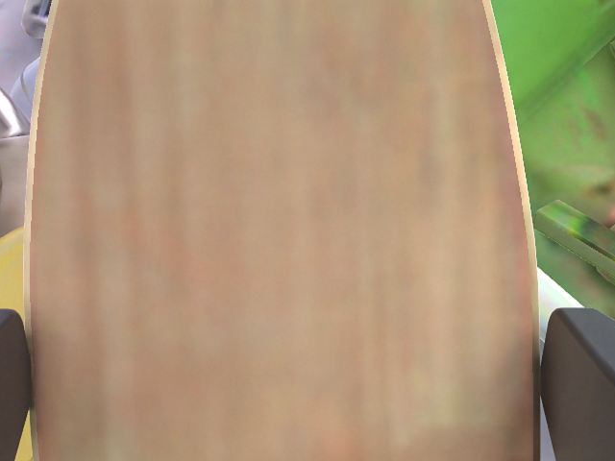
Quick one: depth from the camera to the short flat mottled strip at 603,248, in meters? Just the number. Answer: 0.260
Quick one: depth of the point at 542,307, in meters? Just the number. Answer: 0.162
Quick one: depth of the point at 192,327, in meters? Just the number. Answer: 0.080
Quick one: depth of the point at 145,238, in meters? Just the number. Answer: 0.080
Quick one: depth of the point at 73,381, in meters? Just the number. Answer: 0.080
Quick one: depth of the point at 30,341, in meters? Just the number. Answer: 0.080
